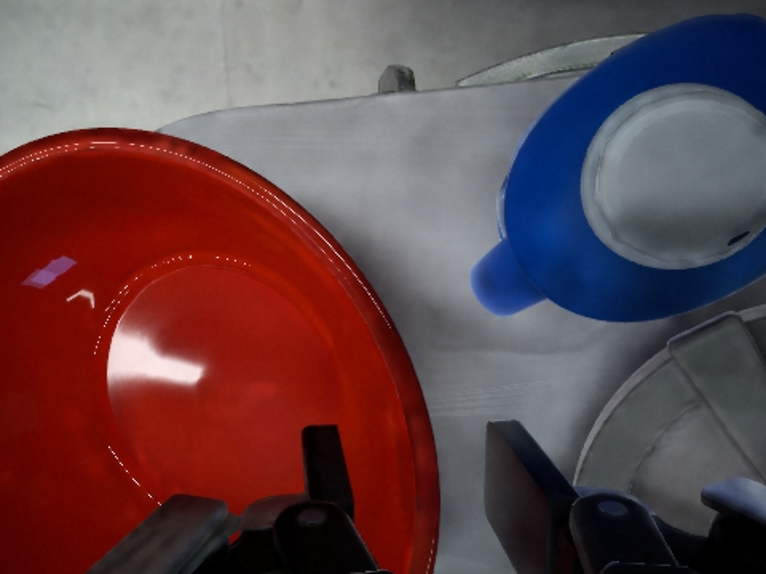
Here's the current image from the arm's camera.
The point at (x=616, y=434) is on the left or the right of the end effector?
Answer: right
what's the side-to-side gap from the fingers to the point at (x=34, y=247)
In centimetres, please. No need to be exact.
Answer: left by 10 centimetres
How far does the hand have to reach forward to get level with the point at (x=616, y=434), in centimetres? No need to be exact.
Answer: 4 centimetres
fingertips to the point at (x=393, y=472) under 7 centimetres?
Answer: yes
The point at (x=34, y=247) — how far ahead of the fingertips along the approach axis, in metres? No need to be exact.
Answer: 0.07 metres
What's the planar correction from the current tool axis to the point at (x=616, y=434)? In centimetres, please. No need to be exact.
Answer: right by 6 centimetres, down by 1 centimetre
